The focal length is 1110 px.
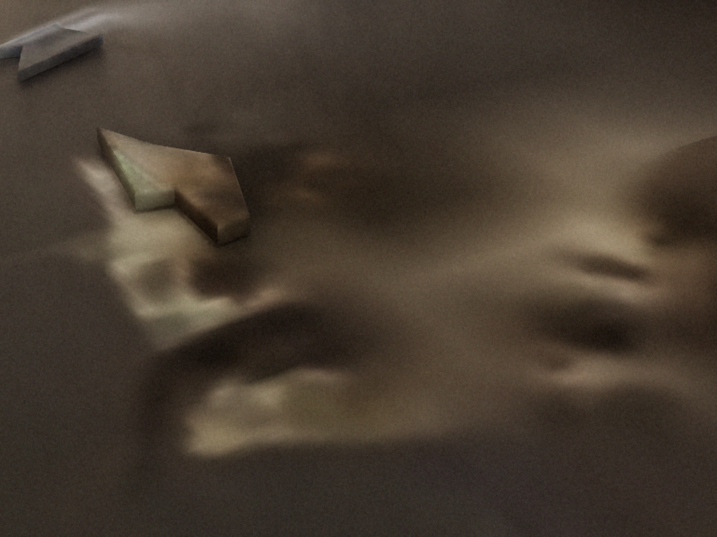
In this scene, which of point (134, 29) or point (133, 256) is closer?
point (133, 256)

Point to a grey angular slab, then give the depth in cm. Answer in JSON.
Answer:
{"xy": [35, 54], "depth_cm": 37.3}

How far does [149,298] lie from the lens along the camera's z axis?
0.252m

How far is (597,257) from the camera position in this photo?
27.8cm

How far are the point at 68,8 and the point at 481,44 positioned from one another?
0.160m

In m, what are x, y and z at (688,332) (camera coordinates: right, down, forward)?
(0.074, 0.014, 0.249)

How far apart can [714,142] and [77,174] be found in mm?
193

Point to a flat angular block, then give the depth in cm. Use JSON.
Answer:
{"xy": [210, 195], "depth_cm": 28.4}

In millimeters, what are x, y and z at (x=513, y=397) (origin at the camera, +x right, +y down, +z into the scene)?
(32, 26, 226)

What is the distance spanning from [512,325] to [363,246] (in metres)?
0.048

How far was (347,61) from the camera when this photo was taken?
1.292 feet

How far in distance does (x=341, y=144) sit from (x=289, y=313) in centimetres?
9.5

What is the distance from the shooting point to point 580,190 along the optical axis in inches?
12.23

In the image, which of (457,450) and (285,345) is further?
(285,345)

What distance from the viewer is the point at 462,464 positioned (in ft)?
0.679

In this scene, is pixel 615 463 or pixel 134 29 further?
pixel 134 29

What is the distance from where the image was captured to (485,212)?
297 mm

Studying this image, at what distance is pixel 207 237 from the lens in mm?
278

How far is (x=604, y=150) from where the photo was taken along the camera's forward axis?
1.100 ft
